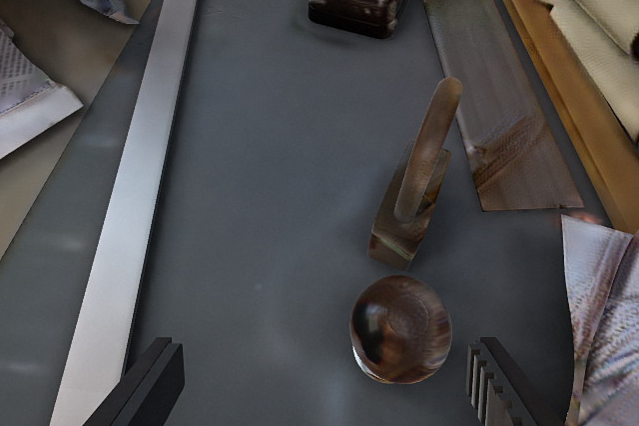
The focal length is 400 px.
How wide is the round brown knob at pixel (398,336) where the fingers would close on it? 3.5 cm
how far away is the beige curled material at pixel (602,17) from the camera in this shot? 27.4 cm
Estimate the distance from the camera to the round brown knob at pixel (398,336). 12.8 cm
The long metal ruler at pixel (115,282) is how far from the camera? 18.8 cm
